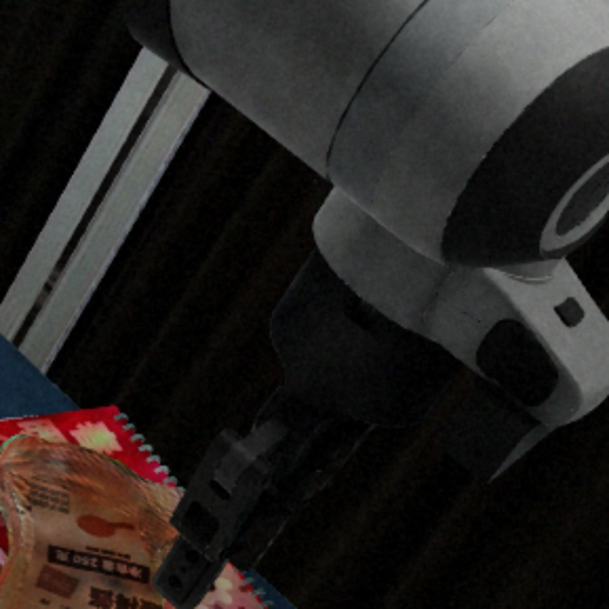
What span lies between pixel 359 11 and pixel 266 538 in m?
0.309

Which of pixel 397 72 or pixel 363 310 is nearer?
pixel 397 72

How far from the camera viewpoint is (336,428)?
696mm

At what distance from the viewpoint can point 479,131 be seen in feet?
1.639

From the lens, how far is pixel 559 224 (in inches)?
21.03

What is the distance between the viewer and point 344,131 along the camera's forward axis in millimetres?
521

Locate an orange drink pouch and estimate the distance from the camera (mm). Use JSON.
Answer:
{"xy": [83, 523], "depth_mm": 843}

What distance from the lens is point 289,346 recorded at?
0.658m

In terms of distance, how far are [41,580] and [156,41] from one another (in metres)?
0.336

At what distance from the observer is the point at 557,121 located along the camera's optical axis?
0.501 m

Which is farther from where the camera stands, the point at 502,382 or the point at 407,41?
the point at 502,382

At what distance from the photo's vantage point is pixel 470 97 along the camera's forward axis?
1.641 feet

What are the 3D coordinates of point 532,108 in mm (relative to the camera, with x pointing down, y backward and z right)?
(-57, -498, 66)

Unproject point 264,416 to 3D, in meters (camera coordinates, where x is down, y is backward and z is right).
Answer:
(0.044, -0.661, -0.016)

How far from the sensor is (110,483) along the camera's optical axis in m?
0.877

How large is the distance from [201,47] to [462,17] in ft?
0.290

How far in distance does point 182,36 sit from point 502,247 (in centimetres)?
12.4
